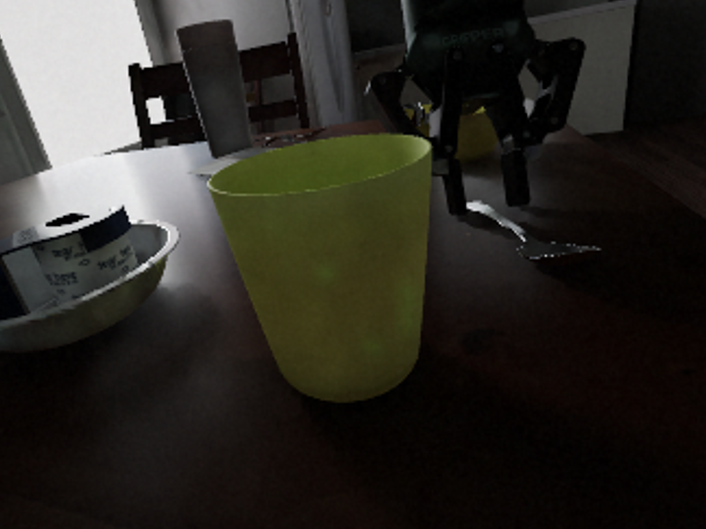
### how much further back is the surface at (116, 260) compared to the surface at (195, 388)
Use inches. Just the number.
1.9

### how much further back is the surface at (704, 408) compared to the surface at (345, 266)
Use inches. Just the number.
1.1

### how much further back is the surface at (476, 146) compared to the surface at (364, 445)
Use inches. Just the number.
10.6

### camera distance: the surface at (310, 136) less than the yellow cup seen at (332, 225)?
no

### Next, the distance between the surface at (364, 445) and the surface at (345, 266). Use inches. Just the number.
2.4

